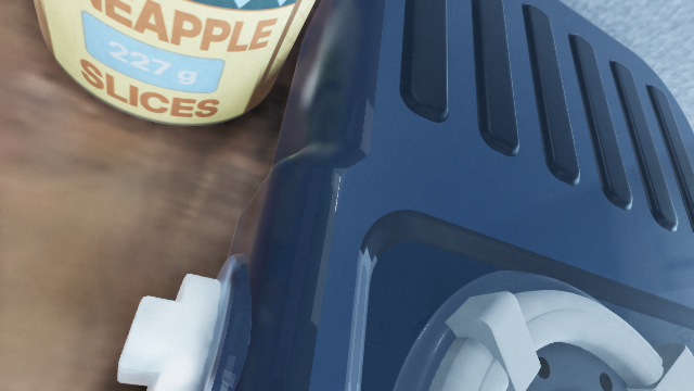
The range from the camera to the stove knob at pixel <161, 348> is 5.9 centimeters.
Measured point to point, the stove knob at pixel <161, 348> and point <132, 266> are 3.6 centimeters apart.
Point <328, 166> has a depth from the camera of 7.2 centimeters.
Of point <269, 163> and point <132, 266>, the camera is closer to point <132, 266>.
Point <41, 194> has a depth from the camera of 8.5 centimeters.
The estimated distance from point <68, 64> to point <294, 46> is 6.8 centimeters.
